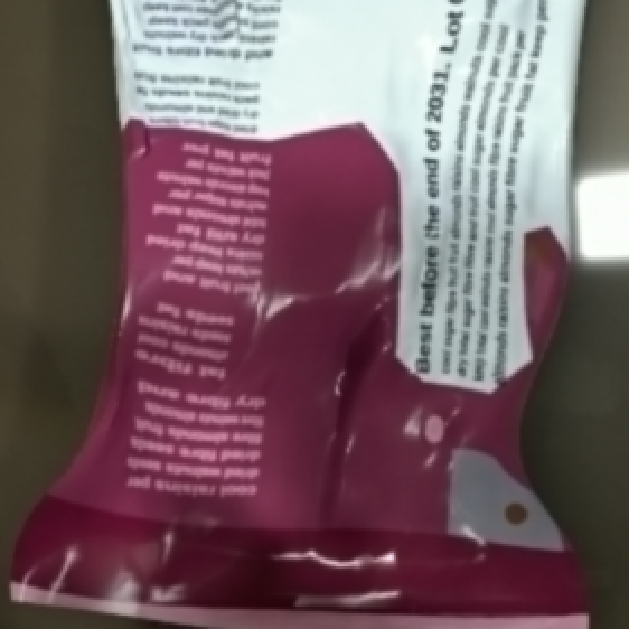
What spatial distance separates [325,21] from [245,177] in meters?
0.026

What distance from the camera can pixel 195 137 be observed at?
0.226 meters

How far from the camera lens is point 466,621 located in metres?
0.223

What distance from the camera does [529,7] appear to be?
0.790ft

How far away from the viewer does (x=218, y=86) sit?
23.1 cm

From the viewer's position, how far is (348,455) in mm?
225

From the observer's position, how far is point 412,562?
8.90 inches

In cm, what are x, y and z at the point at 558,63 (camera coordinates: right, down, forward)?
(3.4, -3.5, 24.1)

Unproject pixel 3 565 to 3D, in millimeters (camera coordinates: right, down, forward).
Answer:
(-50, 40, 267)

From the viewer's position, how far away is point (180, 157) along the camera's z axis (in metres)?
0.224

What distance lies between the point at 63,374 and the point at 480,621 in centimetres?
8.1

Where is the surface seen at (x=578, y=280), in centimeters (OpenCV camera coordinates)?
(3.9, -0.5, 24.7)

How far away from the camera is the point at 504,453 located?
0.233m

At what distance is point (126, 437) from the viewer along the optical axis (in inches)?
8.68
